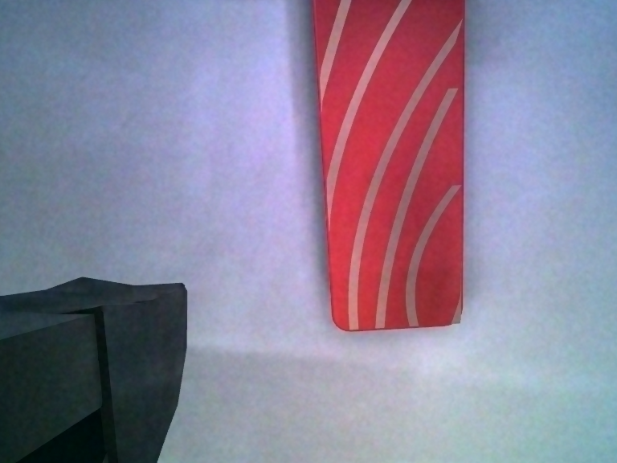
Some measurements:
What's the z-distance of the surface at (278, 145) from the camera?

5.7 inches

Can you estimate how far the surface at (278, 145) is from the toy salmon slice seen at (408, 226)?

1.2 inches

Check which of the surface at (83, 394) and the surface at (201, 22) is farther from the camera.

the surface at (201, 22)

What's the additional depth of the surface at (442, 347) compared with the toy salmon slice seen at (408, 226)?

0.9 inches

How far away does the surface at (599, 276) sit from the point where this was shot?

6.1 inches

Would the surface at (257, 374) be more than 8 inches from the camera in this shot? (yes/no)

no

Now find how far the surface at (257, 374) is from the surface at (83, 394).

4.1 inches

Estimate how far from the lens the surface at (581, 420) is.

6.6 inches

